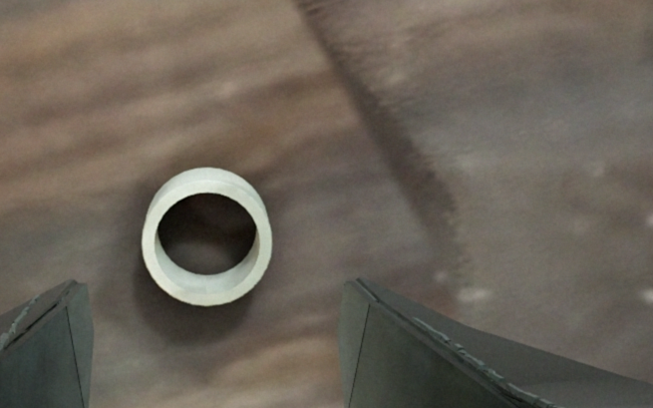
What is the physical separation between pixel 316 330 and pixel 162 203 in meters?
0.04

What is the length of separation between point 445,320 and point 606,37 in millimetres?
85

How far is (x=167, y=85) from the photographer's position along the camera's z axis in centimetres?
15.8

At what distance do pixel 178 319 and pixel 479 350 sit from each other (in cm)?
9.2

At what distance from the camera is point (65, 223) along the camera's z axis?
0.527 feet

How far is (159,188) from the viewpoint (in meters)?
0.16

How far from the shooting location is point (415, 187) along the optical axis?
0.17m

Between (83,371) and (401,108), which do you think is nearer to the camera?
(83,371)

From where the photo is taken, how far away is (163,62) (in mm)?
157

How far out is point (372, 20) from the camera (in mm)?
159

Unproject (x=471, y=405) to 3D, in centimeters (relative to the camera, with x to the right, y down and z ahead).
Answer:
(1.1, 1.6, 7.7)

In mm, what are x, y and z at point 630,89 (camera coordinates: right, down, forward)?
(51, -20, 167)

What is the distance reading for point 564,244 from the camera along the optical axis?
17.3cm

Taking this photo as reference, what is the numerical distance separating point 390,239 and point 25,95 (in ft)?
0.22

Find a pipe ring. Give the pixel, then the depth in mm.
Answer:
(221, 286), 158 mm

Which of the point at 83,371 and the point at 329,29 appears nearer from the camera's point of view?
the point at 83,371

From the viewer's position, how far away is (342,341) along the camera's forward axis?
5.22 inches

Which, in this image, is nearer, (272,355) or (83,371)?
(83,371)
